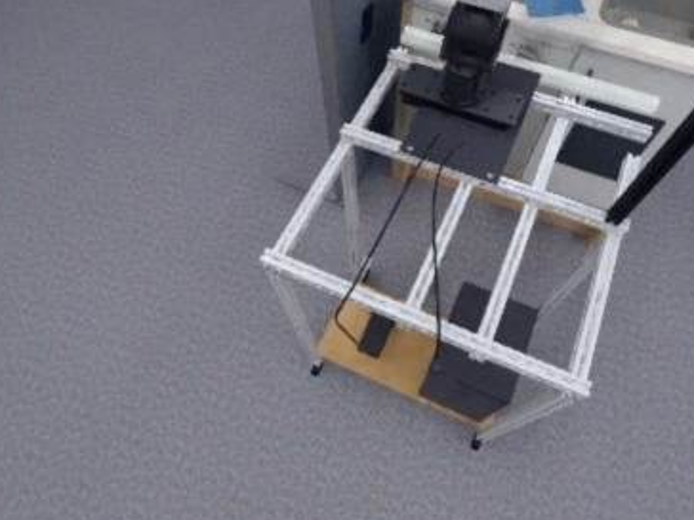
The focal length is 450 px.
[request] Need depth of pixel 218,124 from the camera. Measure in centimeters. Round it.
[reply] 163 centimeters
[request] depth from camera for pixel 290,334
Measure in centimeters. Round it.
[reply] 126 centimeters
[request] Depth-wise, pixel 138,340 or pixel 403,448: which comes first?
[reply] pixel 403,448
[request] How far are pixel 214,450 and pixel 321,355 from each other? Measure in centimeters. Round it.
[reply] 35 centimeters
